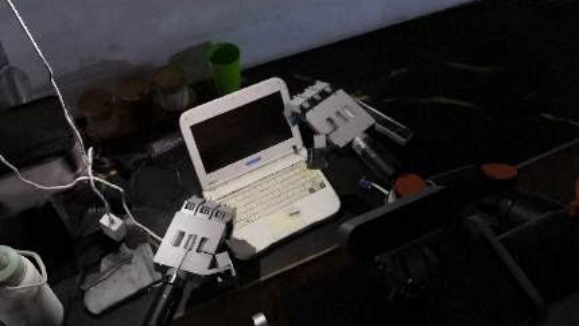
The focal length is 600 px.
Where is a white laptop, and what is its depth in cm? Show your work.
Position in the image: (236, 148)
Endpoints: (227, 95), (260, 180)
Size in the image = sqrt((260 - 227)^2 + (180 - 95)^2) = 91 px
Real size ≈ 22.3 cm
Depth = focal length * real size / size in the image = 600 * 22.3 / 91 = 147.0 cm
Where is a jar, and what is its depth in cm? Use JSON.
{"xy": [108, 125], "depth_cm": 150.5}
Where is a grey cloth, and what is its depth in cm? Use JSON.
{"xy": [129, 279], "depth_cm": 126.5}
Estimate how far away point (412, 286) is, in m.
0.75
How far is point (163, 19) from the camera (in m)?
1.48
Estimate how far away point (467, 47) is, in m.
1.83
